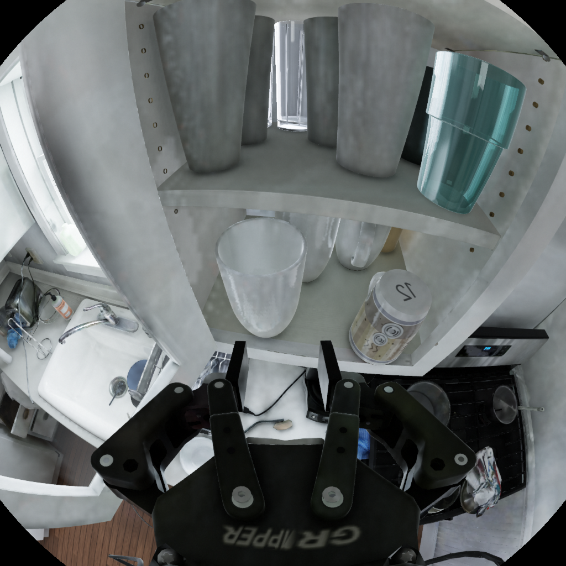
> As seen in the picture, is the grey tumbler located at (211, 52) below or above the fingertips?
above
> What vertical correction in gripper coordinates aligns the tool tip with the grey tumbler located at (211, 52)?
22 cm up
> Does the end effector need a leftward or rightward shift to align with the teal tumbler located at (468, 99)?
right
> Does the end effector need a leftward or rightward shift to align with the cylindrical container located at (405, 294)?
right
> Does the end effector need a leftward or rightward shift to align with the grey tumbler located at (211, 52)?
left
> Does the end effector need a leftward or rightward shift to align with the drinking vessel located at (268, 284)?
left
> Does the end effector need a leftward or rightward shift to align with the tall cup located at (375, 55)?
right
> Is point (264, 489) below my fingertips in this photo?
yes
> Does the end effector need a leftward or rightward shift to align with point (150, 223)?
left
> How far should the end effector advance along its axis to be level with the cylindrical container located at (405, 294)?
11 cm
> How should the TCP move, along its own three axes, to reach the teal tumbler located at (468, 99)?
13 cm right; 19 cm up; 1 cm forward
